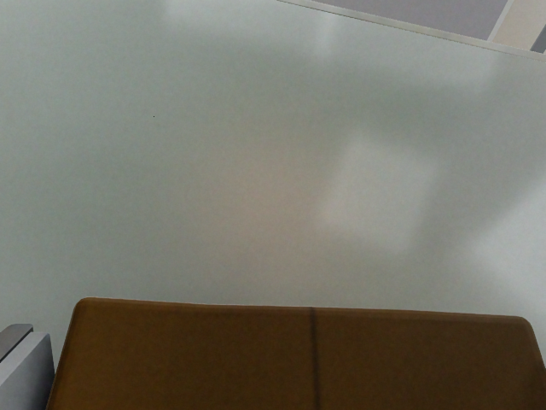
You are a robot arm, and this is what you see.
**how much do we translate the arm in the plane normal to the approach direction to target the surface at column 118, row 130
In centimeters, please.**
6.7 cm to the left and 3.2 cm up

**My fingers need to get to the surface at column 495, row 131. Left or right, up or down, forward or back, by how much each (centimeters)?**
9.1 cm to the right, 3.0 cm up and 13.3 cm forward

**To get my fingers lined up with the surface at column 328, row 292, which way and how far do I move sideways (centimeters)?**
1.1 cm to the right

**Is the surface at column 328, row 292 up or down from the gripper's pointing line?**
down

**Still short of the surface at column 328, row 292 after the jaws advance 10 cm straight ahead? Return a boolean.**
false

